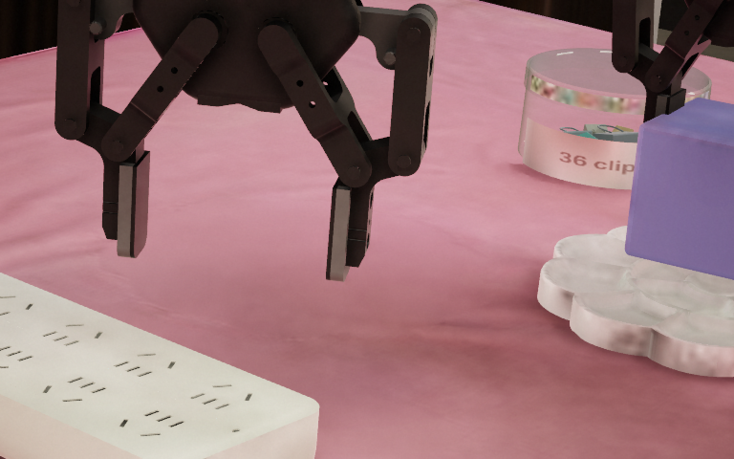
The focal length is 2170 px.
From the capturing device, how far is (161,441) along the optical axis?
0.80 metres

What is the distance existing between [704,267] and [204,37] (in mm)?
338

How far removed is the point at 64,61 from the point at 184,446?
0.15 meters

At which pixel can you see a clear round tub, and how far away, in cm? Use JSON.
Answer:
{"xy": [594, 156], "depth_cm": 124.4}

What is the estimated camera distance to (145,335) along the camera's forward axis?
0.90 m

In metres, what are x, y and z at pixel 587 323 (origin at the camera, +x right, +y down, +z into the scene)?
(0.103, 0.044, 1.013)

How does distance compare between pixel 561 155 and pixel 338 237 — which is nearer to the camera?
pixel 338 237

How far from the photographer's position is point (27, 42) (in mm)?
1796

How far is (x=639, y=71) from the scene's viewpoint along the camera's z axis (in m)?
1.05

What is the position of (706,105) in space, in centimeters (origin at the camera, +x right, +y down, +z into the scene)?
(16.6, -6.1, 106.4)

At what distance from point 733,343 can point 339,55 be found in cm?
30.7

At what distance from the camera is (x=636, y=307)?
1.04m

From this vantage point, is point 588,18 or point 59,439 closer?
point 59,439

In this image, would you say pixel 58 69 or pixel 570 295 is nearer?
pixel 58 69

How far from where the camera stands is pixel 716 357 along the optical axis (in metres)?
0.98

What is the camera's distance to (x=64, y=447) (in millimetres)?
814

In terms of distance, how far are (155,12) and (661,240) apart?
1.102 ft

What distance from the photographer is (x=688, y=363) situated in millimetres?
986
